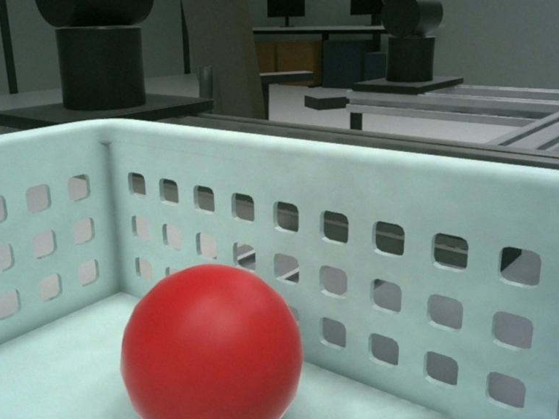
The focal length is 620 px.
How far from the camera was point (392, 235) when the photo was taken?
0.280 m

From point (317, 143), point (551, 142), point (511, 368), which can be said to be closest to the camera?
point (511, 368)

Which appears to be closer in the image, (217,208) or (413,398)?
(413,398)

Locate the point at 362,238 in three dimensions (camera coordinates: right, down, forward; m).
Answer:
(0.022, 0.008, 0.163)

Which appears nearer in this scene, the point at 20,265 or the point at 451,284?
the point at 451,284

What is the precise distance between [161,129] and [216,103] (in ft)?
4.791

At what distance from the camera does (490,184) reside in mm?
140

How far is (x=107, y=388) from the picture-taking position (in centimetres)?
17.3

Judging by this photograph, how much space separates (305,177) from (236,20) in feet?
3.919

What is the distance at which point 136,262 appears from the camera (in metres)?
0.225

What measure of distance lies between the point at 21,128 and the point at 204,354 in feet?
1.204

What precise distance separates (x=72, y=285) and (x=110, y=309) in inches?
0.64

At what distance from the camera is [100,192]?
21.9cm

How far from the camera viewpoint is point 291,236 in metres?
0.178

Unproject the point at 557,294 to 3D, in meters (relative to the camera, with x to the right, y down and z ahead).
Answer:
(0.060, 0.019, 0.137)

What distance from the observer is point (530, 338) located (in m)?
0.205

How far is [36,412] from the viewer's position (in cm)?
16.2
